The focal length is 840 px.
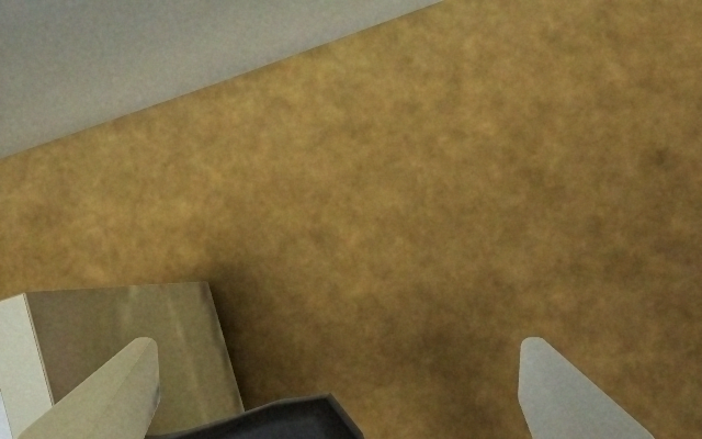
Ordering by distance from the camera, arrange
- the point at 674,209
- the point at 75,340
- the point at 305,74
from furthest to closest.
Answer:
the point at 305,74 > the point at 674,209 > the point at 75,340

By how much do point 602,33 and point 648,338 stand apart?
0.485ft

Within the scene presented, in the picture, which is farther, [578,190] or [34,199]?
[34,199]

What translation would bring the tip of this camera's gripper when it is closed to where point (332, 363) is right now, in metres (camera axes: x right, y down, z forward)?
(-0.006, 0.039, 0.235)

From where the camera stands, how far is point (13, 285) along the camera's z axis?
44.5cm

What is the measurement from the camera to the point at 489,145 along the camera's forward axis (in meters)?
0.412

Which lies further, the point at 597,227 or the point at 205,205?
the point at 205,205

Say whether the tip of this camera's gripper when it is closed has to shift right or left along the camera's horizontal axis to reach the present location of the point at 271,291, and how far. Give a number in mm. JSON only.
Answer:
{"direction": "left", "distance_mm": 38}

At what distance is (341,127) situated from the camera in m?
0.423

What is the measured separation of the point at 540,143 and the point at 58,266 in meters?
0.256

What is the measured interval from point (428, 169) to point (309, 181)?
0.060 metres

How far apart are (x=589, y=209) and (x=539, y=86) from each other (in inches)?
2.54

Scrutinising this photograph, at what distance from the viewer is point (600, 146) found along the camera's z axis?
40.4 cm

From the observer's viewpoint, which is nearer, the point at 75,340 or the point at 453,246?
the point at 75,340

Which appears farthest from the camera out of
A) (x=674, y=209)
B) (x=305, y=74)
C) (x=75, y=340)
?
(x=305, y=74)

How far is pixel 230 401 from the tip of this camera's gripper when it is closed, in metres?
0.230

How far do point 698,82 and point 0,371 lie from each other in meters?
0.326

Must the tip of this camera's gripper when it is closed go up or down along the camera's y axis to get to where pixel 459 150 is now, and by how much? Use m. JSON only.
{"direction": "up", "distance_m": 0.066}

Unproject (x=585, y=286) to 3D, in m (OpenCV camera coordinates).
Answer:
(0.112, 0.032, 0.402)

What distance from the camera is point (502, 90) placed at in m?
0.412

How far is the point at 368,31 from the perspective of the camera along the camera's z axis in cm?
42.3

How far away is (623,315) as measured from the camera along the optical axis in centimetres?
39.9

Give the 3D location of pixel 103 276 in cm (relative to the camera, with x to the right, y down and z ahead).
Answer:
(-12.9, 2.9, 43.8)

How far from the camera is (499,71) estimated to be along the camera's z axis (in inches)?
16.24

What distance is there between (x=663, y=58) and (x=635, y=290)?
11.1cm

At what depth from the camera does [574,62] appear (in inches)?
16.04

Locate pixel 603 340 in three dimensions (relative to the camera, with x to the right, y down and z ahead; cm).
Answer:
(12.0, 5.8, 39.9)
